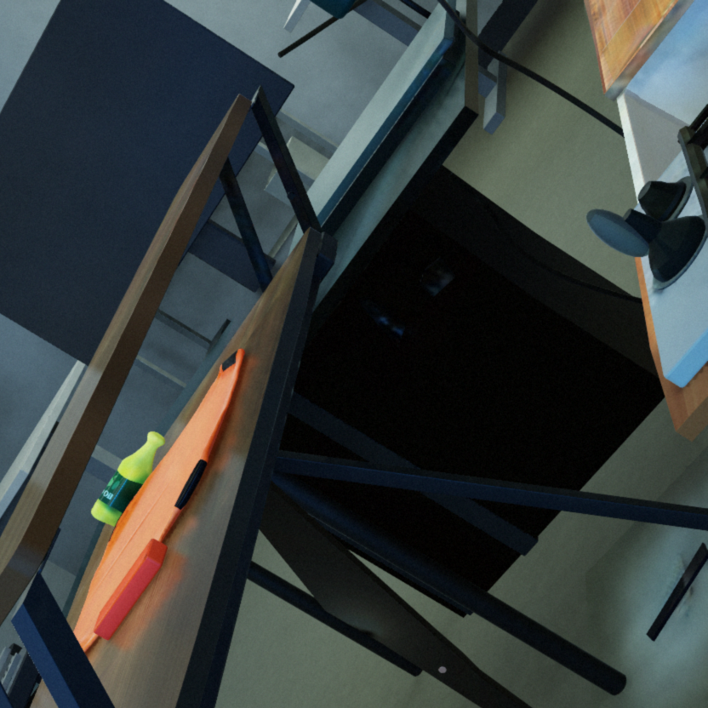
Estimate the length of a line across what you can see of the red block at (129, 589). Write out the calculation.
Physical size ≈ 9.1 cm
Endpoints: (98, 635), (162, 543)
Apparent size = sqrt((162 - 98)^2 + (635 - 543)^2) = 112 px
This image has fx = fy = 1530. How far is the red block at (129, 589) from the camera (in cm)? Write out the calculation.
Depth = focal length * physical size / apparent size = 1530 * 9.1 / 112 = 124.3 cm
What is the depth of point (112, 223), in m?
2.239
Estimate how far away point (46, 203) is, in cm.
223.8
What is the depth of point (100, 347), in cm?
113.6
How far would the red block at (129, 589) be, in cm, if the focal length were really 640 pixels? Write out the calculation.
Depth = focal length * physical size / apparent size = 640 * 9.1 / 112 = 52.0 cm
